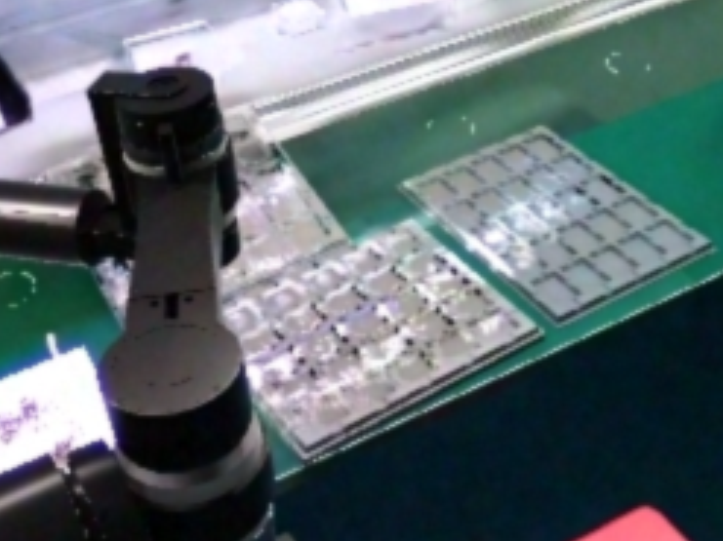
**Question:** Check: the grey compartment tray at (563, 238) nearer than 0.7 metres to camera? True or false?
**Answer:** False.

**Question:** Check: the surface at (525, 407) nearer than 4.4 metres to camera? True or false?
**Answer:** True.

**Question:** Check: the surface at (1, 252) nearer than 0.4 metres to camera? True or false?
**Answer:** False.

